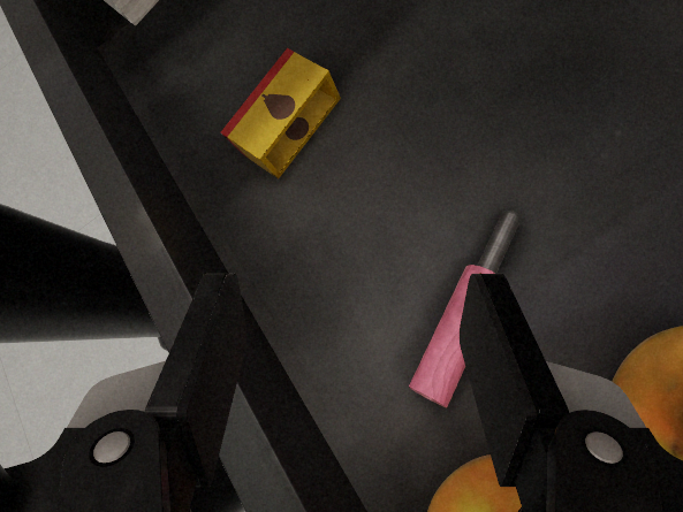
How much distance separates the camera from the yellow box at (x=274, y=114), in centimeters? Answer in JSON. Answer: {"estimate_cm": 29.4}
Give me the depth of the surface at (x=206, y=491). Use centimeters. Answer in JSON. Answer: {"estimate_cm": 39.7}
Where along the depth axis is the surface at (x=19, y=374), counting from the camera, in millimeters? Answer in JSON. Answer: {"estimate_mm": 1303}
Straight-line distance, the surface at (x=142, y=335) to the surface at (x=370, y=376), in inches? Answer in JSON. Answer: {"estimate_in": 15.0}
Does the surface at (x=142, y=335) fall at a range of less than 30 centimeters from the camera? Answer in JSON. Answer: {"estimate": false}
